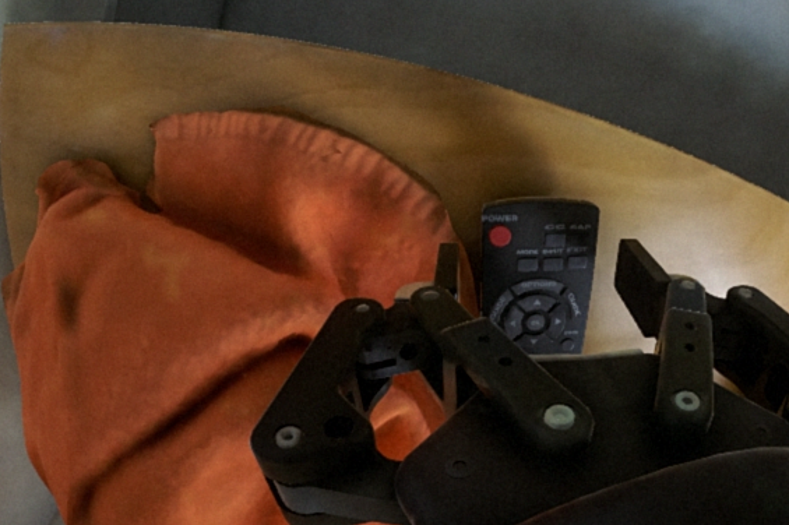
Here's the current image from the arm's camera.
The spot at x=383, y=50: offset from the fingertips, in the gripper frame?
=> 10.1 cm left, 9.1 cm up, 25.5 cm forward.
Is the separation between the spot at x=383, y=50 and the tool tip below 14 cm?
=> No.
